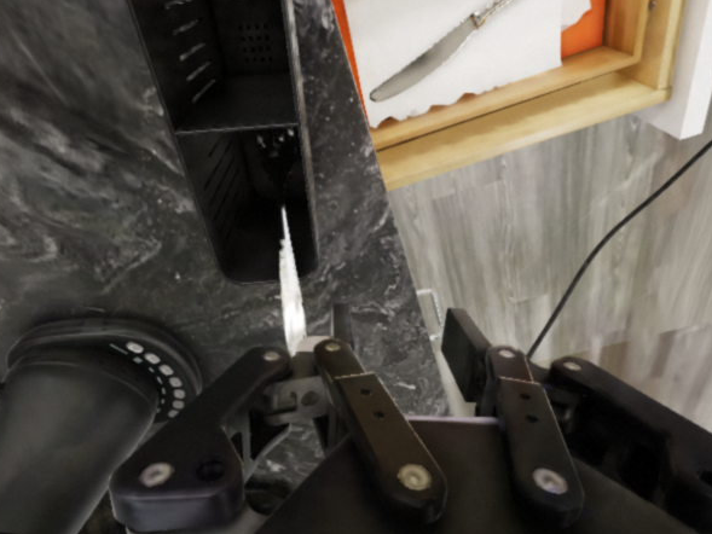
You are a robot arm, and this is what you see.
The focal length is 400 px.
Q1. Is the separation between the black kettle seen at (57,434) and the camera under 600mm? Yes or no?
A1. yes

Q2. distance the white paper seen at (510,40) and the black cutlery box seen at (231,166)
A2. I'd say 305mm.

Q3. Based on this photo, what's the distance between the butter knife seen at (433,59) and the spot at (649,210)?
A3. I'd say 1350mm.

Q4. Please tell me the depth of the butter knife seen at (433,59) as seen from the camera.
A4. Approximately 412mm.

Q5. I need to know: is the black cutlery box seen at (231,166) nearer the camera than the white paper seen at (510,40) is? Yes or no?
A5. yes

Q6. depth from camera for the spot at (110,123)
A6. Around 298mm.

Q7. Measure the straight-line distance from the black kettle seen at (57,434) to the spot at (551,85).
A7. Roughly 535mm.

